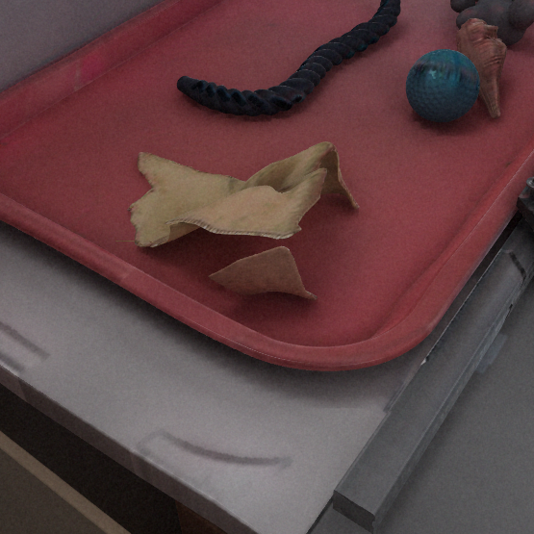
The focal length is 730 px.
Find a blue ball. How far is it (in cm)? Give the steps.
Pixel: (453, 86)
Edge pixels: (406, 85), (479, 85)
Size in pixels = 479 − 406 = 73 px
True size ≈ 4.0 cm
Depth = focal length × true size ÷ size in pixels = 730 × 4.0 ÷ 73 = 40.0 cm
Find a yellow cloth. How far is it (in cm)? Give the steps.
Pixel: (192, 200)
Edge pixels: (136, 200), (347, 188)
Size in pixels = √((347 − 136)² + (200 − 188)²) = 211 px
True size ≈ 10.9 cm
Depth = focal length × true size ÷ size in pixels = 730 × 10.9 ÷ 211 = 37.7 cm
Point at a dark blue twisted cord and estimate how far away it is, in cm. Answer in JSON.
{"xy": [213, 99], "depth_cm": 44.0}
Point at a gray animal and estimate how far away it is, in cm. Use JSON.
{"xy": [501, 8], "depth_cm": 48.1}
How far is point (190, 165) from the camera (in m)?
0.41
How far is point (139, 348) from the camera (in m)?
0.32
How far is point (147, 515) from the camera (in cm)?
32.6
